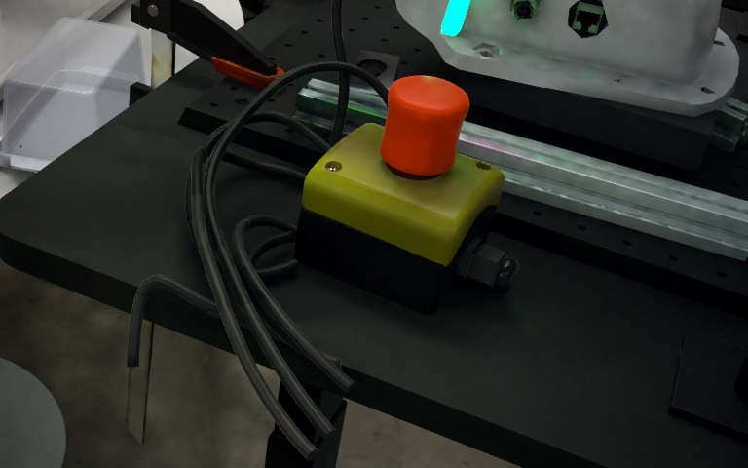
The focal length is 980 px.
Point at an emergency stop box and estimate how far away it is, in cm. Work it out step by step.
Location: (363, 239)
Endpoints: (303, 184), (517, 261)
Size in the image = sqrt((517 - 303)^2 + (261 - 184)^2) = 227 px
Real size ≈ 11.2 cm
Distance = focal length * real size / size in the image = 980 * 11.2 / 227 = 48.4 cm
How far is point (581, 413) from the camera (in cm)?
43.9
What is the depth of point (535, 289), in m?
0.51
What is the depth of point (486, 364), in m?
0.46
